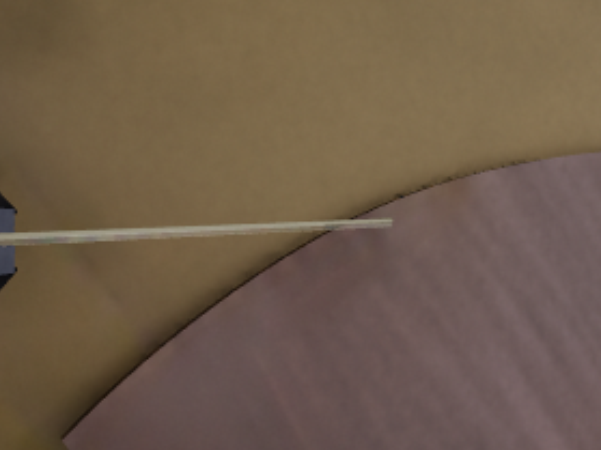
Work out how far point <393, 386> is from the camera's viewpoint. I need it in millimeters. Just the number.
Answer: 251
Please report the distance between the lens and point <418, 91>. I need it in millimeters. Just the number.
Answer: 263
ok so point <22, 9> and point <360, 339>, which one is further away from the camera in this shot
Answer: point <360, 339>
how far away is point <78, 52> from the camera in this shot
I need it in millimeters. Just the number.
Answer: 214
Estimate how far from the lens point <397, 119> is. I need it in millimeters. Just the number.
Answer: 259
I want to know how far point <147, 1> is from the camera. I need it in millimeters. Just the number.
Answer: 223
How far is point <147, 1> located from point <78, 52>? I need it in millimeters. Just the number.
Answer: 28
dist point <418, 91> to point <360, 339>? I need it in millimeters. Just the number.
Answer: 92
